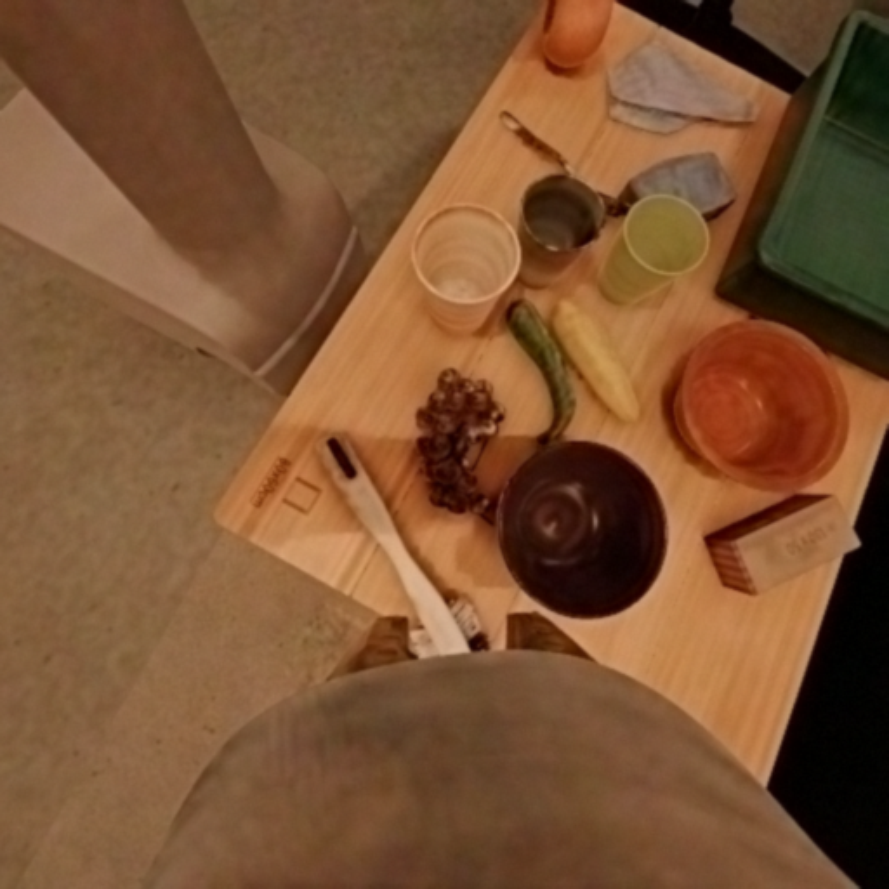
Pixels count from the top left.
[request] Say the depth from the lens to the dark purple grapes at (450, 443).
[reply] I'd estimate 335 mm.
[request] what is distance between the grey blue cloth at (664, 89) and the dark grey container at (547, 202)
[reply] They're about 270 mm apart.
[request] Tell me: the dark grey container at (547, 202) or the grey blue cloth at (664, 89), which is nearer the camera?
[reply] The dark grey container is in front.
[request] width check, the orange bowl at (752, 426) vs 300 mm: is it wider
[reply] no
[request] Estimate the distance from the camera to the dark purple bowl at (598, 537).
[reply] Roughly 339 mm.
